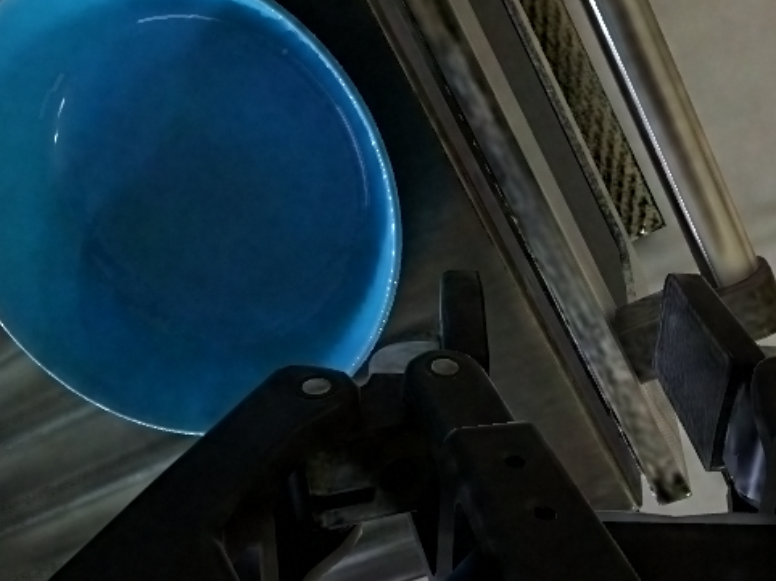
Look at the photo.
<question>Which of the point at column 36, row 68 and the point at column 631, row 506 sits nearer to my fingertips? Answer in a sentence.</question>
<answer>The closer one is the point at column 631, row 506.</answer>
<question>Left or right: where is the blue bowl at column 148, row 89 relative to the jaws? Tell me briefly.</question>
<answer>From what I can see, left.</answer>
<question>Measure how far the blue bowl sits above or below the gripper's centerline in the wrist view. Report lengths in cm. No need to be exact. Answer in a sentence.</question>
<answer>The blue bowl is 3 centimetres up.</answer>
